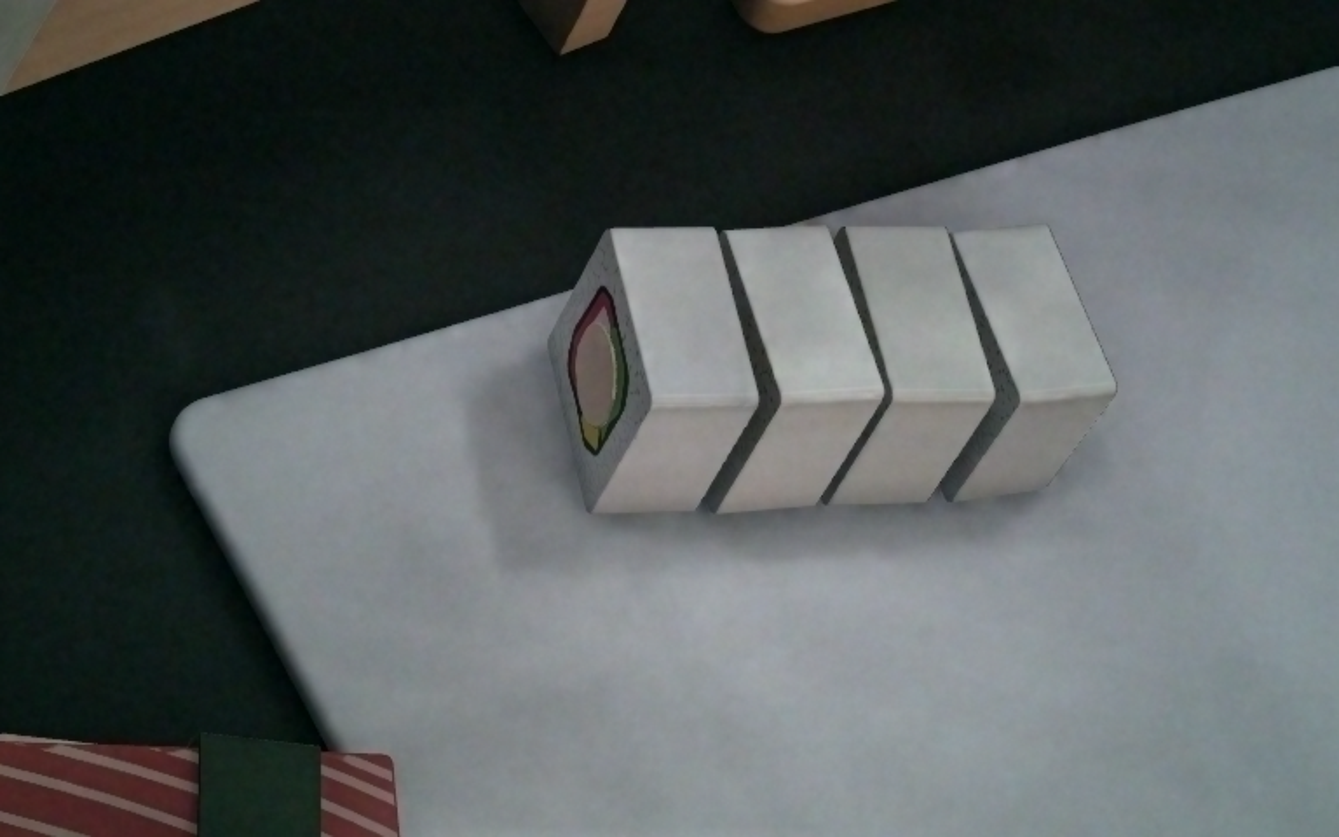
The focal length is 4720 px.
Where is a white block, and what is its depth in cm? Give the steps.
Pixel: (792, 396)
Edge pixels: (552, 372), (1108, 365)
Size in pixels = √((1108 - 552)² + (372 - 365)²) = 556 px
Real size ≈ 10.0 cm
Depth = focal length · real size / size in pixels = 4720 · 10.0 / 556 = 84.9 cm
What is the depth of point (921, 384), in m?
0.835
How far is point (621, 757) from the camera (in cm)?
81.7
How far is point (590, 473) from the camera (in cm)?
84.0
